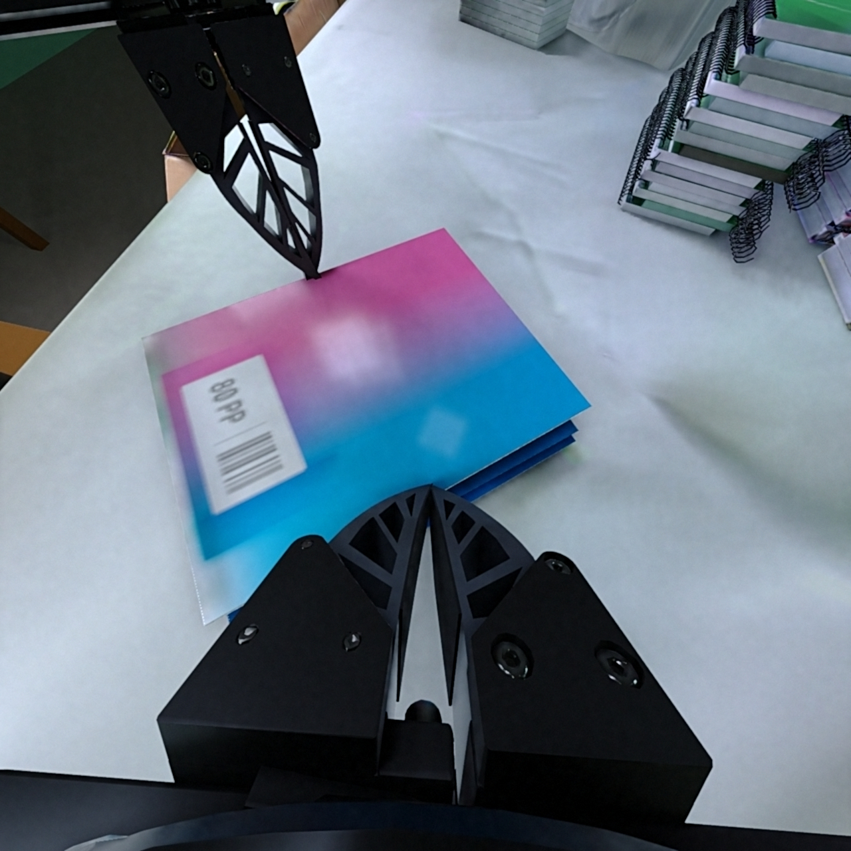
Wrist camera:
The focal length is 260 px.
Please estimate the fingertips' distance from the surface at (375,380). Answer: 69 millimetres
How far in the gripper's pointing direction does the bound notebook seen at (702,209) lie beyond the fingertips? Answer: 152 millimetres
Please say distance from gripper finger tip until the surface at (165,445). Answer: 129 millimetres
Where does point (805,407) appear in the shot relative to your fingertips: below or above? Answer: Above
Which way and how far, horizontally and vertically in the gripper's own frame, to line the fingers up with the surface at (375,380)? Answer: Left 29 millimetres / up 56 millimetres
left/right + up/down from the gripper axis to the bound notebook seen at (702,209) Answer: Right 225 millimetres / up 188 millimetres
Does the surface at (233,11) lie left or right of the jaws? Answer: Left
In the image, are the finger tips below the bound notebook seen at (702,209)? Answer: Yes
